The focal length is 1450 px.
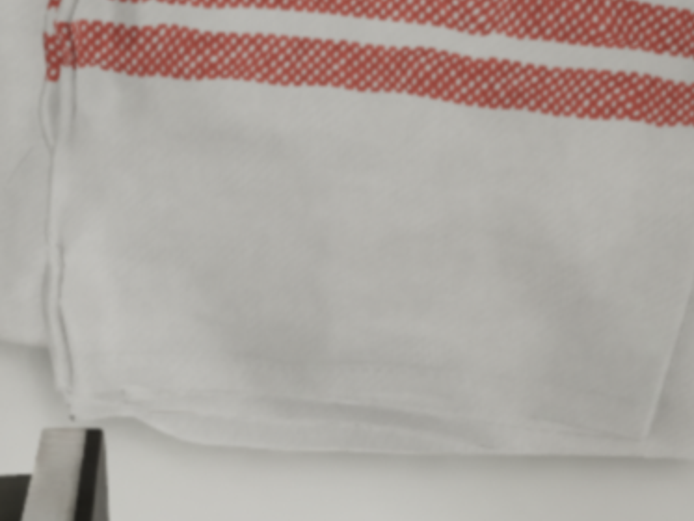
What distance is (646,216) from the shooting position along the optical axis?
1.006 ft

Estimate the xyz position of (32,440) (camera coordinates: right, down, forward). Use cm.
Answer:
(-7.1, 4.0, 32.0)

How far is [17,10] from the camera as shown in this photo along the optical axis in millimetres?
286

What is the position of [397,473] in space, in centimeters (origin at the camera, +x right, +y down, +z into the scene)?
(1.1, 4.8, 32.8)

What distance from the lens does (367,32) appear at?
0.29 m

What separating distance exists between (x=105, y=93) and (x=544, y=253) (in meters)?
0.10

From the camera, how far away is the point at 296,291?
0.31m

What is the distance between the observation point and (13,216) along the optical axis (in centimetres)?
29.8

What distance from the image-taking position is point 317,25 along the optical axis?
291mm

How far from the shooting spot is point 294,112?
0.29 meters

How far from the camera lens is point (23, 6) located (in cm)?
28.6

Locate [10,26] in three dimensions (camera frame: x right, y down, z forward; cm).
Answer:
(-6.7, -4.6, 28.7)

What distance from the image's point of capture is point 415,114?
0.976ft
